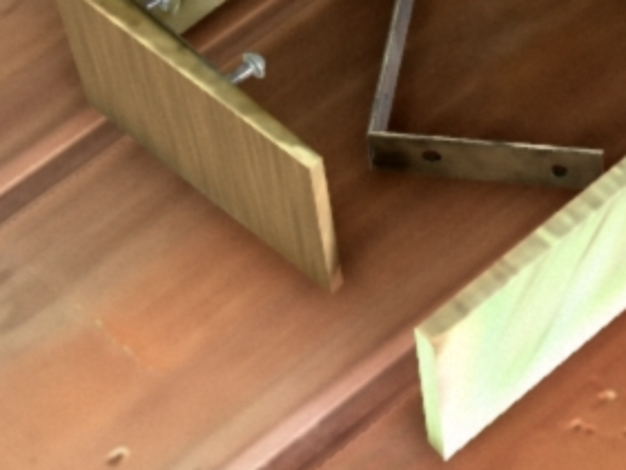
Input: Tell me the distance from the camera to the metal angle bracket near <497, 154>. Measure in cm.
Output: 59.3 centimetres
Input: What's the depth to point <313, 183>, in cm?
Output: 54.6 centimetres
Input: From where this photo was taken, how far away is point <622, 221>, in cm?
Output: 54.0 centimetres
